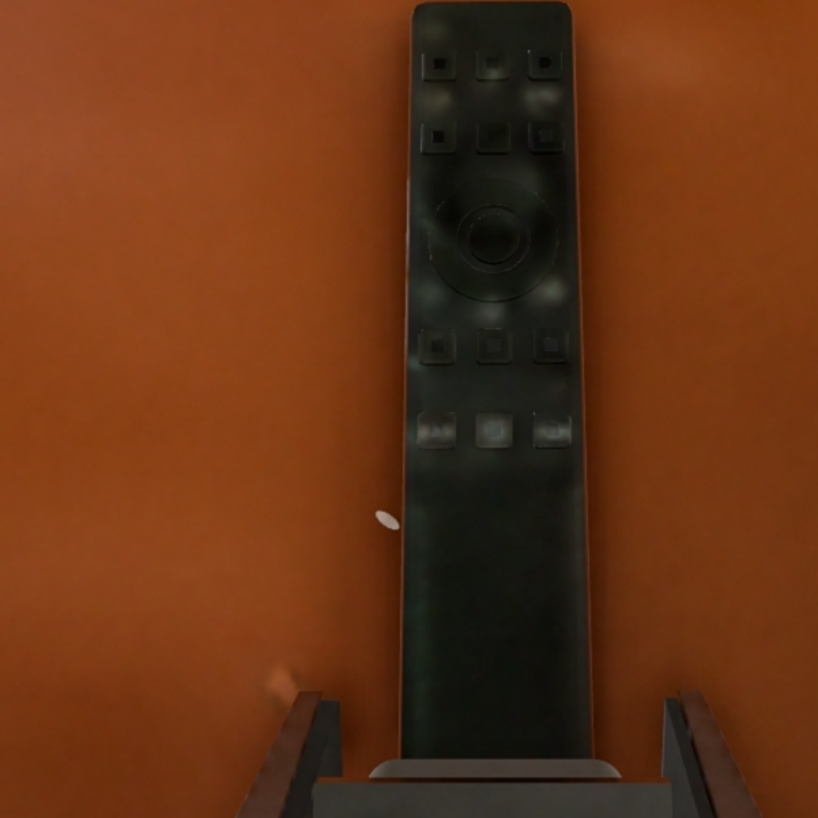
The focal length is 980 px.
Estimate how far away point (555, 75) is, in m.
0.195
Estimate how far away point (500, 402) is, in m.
0.181
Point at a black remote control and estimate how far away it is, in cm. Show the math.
Location: (498, 343)
Edges: (404, 380), (583, 380)
Size in the image = 583 - 404 = 179 px
True size ~ 3.4 cm
Depth = focal length * true size / size in the image = 980 * 3.4 / 179 = 18.6 cm
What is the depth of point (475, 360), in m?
0.182
